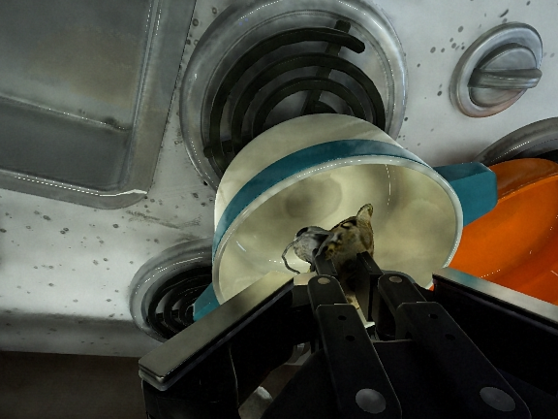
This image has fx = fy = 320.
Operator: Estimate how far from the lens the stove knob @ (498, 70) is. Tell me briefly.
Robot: Measured from the camera, the stove knob @ (498, 70) is 0.185 m away.
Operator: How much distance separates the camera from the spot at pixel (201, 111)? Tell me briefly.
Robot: The camera sees the spot at pixel (201, 111) at a depth of 0.167 m.
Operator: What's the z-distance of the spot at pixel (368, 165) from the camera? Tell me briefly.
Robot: The z-distance from the camera to the spot at pixel (368, 165) is 0.194 m.
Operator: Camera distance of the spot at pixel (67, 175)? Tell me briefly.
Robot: Looking through the camera, the spot at pixel (67, 175) is about 0.188 m away.
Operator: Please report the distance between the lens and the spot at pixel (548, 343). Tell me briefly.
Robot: The range from the camera to the spot at pixel (548, 343) is 0.092 m.
